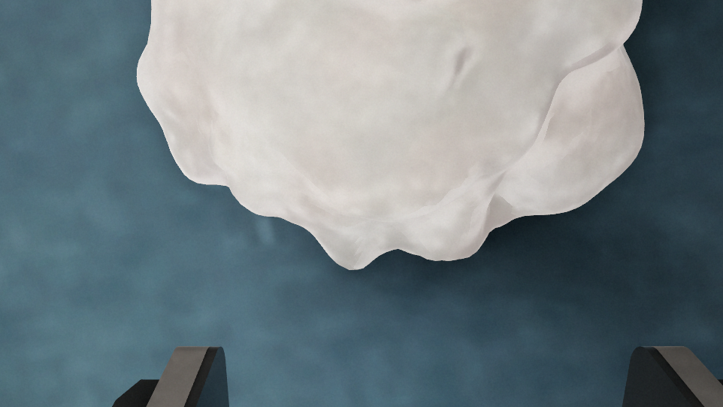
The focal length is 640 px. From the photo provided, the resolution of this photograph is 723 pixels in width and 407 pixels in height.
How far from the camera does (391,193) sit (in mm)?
122

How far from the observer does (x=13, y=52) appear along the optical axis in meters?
0.20

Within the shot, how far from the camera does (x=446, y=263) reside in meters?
0.20

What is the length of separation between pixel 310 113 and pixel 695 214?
0.14m

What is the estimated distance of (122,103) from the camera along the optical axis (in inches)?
7.71

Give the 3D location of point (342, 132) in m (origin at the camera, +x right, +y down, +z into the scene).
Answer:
(-0.004, -0.013, 0.120)

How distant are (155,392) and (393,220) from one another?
5.9cm

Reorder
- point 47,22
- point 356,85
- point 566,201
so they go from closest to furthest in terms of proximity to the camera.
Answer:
point 356,85, point 566,201, point 47,22

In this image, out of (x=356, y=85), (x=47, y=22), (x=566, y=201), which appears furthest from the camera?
(x=47, y=22)

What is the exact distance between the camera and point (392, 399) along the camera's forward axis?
19.9cm

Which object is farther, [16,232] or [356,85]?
[16,232]

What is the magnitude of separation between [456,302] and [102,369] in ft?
0.37

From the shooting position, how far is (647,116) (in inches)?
7.74

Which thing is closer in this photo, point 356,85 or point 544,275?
point 356,85

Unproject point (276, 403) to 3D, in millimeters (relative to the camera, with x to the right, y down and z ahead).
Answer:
(-26, 63, 198)

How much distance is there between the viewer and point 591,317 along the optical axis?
0.20 meters

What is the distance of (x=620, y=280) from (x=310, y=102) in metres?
0.13

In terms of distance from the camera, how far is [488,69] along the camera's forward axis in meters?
0.12

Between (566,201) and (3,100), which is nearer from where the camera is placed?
(566,201)

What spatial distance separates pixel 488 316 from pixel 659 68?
0.09 meters

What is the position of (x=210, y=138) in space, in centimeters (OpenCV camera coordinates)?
(-3.3, -1.4, 13.9)

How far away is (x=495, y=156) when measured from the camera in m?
0.12

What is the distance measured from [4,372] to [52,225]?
0.160 feet
